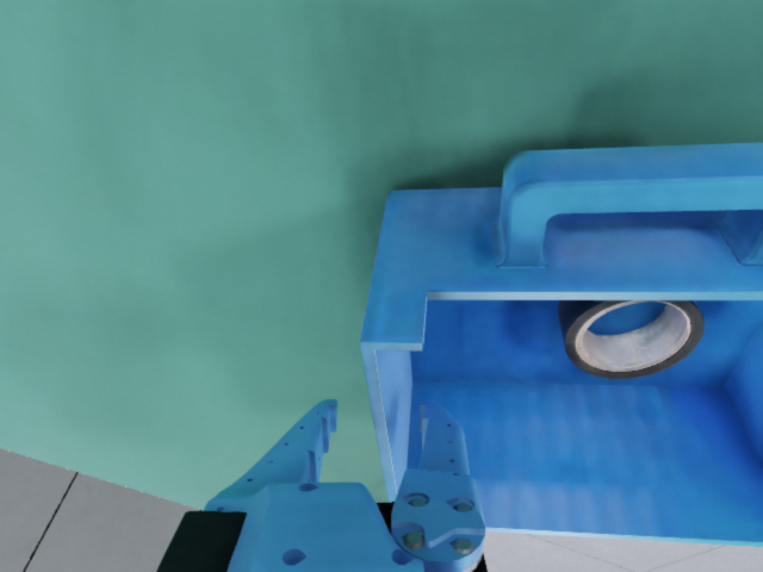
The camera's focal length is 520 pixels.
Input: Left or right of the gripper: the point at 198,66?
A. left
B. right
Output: A
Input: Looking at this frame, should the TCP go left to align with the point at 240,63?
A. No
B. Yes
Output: B
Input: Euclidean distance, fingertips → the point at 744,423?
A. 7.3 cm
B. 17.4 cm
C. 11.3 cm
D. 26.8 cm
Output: B
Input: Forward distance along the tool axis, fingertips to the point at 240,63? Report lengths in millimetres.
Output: 18 mm.
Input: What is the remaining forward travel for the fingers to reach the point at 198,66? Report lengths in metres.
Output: 0.019 m.
